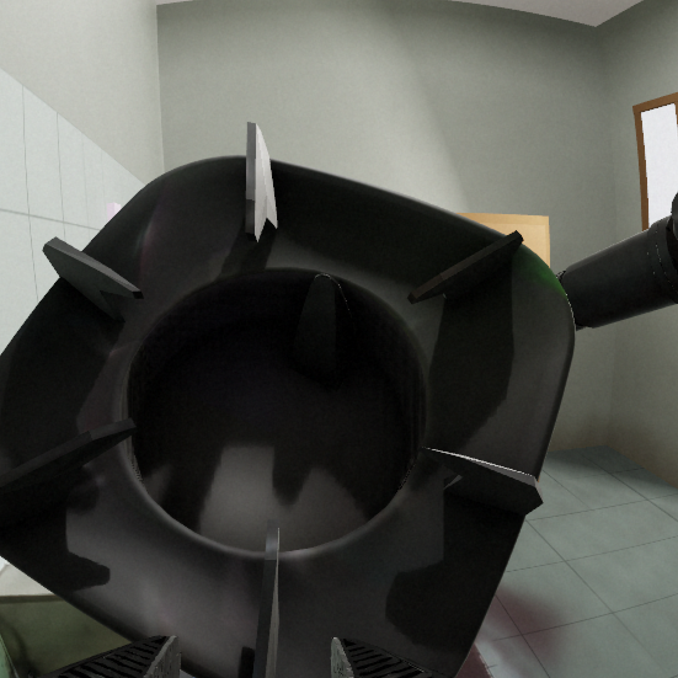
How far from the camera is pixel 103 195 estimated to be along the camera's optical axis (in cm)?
139.8

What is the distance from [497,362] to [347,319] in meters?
0.073

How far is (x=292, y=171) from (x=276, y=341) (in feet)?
0.287

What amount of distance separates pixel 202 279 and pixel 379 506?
0.133 meters

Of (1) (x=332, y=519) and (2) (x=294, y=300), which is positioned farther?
(2) (x=294, y=300)

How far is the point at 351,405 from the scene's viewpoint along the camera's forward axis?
26.0cm

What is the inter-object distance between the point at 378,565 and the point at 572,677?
170.4 centimetres

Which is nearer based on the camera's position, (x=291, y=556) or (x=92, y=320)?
(x=291, y=556)

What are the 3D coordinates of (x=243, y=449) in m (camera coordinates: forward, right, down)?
(0.243, -0.044, 0.051)

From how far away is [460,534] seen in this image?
0.191 metres

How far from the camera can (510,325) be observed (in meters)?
0.239

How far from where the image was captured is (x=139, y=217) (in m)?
0.246

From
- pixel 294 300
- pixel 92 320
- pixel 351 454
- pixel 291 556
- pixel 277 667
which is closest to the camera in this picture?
pixel 277 667

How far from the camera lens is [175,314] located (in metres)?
0.242

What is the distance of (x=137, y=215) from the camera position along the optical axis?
0.245 metres

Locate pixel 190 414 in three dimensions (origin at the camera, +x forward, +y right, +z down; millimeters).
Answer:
(250, -71, 35)

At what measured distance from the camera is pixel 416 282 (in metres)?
0.253
